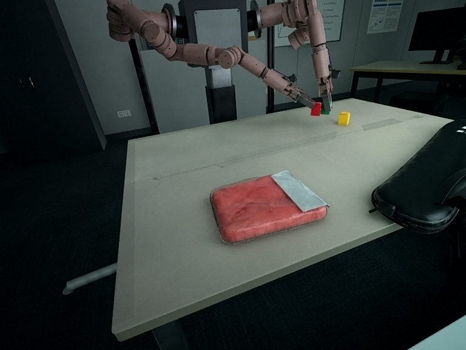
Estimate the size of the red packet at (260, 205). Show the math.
Actual span ≈ 20.4 cm
Opposite edges: (214, 218), (313, 192)
Apparent span = √((313 − 214)² + (218 − 192)²) = 102 px
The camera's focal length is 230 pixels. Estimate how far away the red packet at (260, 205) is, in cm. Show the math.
Depth = focal length × actual span / apparent span = 230 × 20.4 / 102 = 46.0 cm
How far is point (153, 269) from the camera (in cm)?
37.5
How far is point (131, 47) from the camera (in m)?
1.350
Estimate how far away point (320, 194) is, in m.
0.515
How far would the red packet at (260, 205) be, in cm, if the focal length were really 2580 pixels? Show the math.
Depth = focal length × actual span / apparent span = 2580 × 20.4 / 102 = 516.0 cm
